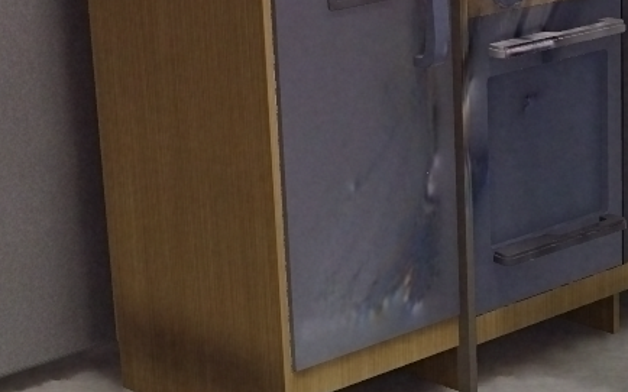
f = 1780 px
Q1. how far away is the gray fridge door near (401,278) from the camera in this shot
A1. Somewhere near 2.31 m.

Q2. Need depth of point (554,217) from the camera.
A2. I'd estimate 2.48 m.

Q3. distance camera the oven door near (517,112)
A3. Approximately 2.40 m.

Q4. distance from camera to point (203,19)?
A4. I'd say 2.18 m.

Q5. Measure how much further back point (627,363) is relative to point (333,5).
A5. Roughly 0.35 m.

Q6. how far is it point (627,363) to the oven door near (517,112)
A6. I get 0.40 m.

